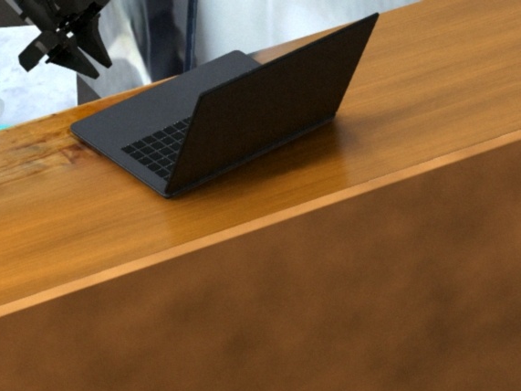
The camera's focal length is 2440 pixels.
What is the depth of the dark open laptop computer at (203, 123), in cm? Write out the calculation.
Physical size: about 37.6 cm
Edge pixels: (115, 163), (362, 51)
Size in the image = sqrt((362 - 115)^2 + (163 - 51)^2) = 271 px
Distance = focal length * physical size / size in the image = 2440 * 37.6 / 271 = 338.5 cm
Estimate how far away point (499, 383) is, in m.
3.729
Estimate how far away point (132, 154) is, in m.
3.390
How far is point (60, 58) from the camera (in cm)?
357.8
